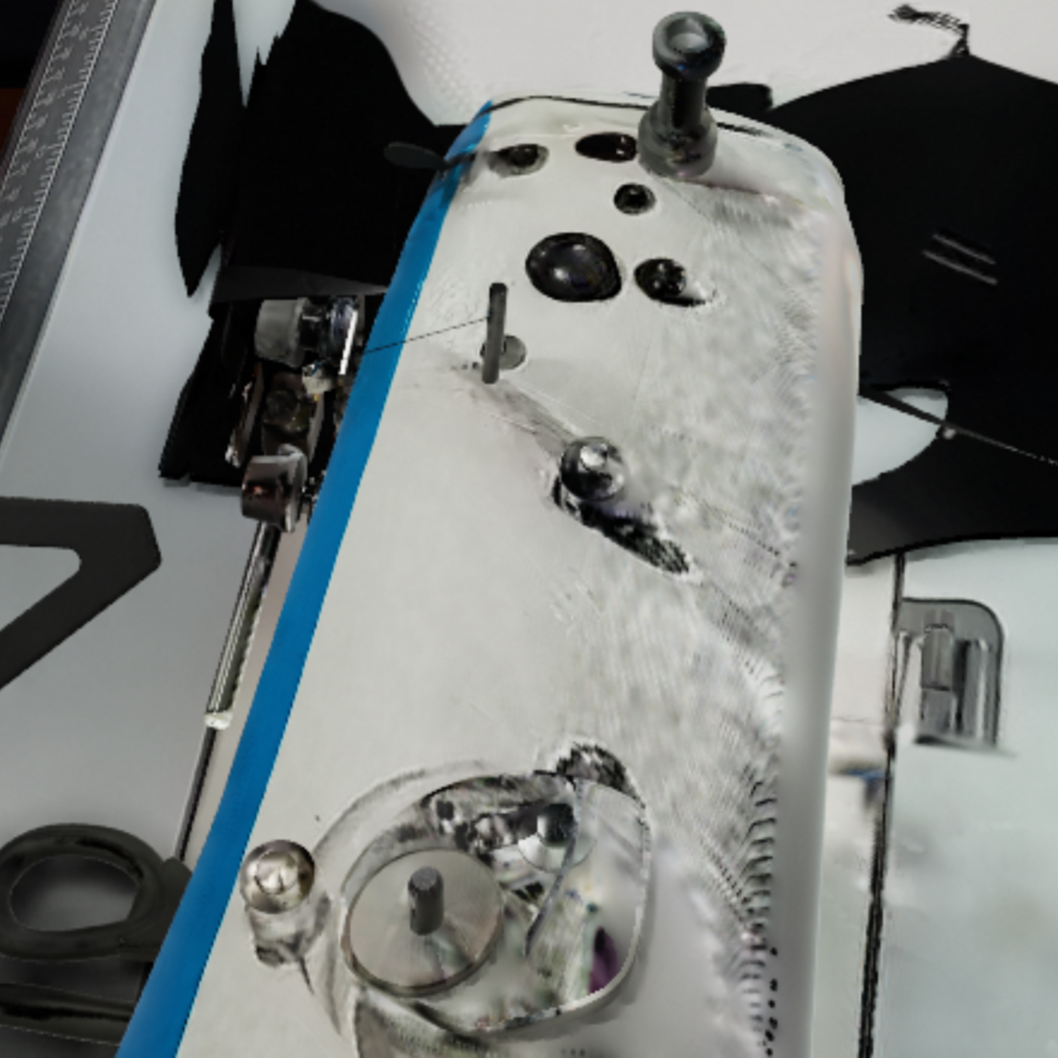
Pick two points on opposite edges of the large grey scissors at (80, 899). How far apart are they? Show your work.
True size ≈ 3.5 cm
Endpoints: (80, 822), (80, 961)
Apparent size = 961 - 822 = 139 px
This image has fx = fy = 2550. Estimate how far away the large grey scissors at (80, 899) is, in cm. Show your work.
Distance from the camera = focal length * true size / apparent size = 2550 * 3.5 / 139 = 64.2 cm
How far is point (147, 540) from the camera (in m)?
0.55
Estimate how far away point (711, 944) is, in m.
0.43
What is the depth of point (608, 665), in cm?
45.2
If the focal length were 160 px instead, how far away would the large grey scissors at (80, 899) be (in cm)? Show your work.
Distance from the camera = focal length * true size / apparent size = 160 * 3.5 / 139 = 4.0 cm
